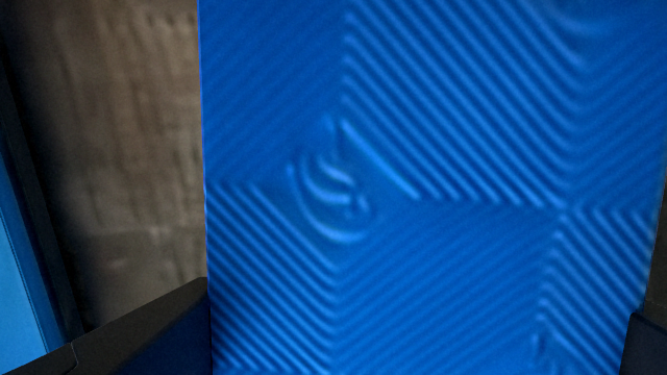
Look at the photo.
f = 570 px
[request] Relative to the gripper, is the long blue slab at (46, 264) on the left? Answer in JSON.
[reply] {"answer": true}
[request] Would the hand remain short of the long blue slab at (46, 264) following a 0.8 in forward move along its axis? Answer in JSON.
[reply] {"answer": true}
